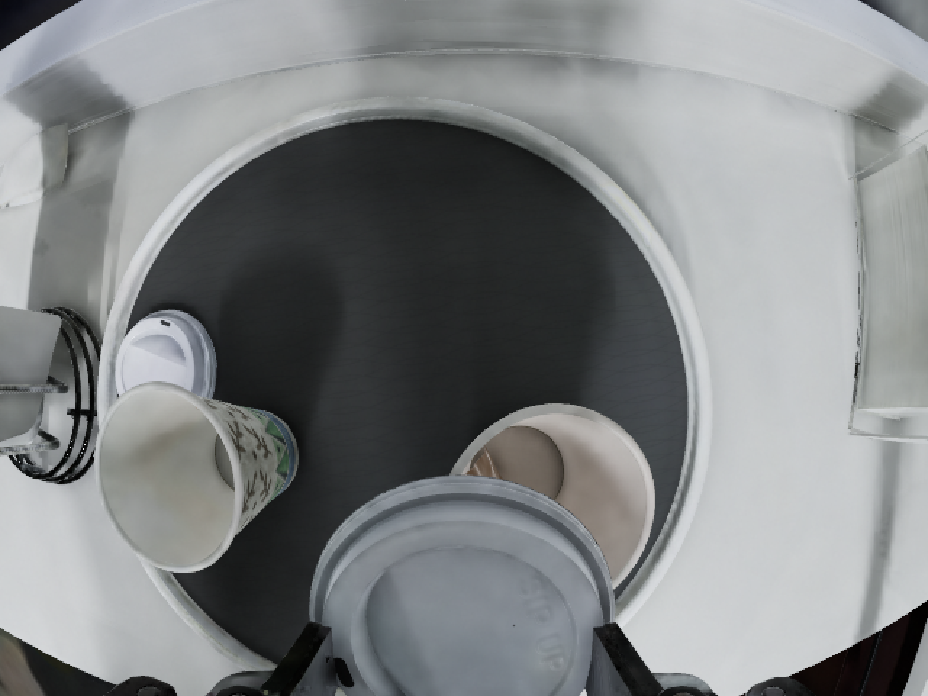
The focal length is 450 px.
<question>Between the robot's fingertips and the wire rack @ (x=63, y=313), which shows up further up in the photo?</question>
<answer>The wire rack @ (x=63, y=313)</answer>
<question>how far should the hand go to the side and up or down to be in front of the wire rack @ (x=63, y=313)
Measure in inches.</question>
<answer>Left: 13.9 inches; up: 5.1 inches</answer>
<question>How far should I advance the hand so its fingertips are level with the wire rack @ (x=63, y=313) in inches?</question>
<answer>6.5 inches</answer>
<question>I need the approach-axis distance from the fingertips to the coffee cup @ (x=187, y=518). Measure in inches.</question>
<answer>3.9 inches</answer>
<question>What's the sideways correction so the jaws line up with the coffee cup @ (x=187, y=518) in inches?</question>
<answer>Left: 6.1 inches</answer>
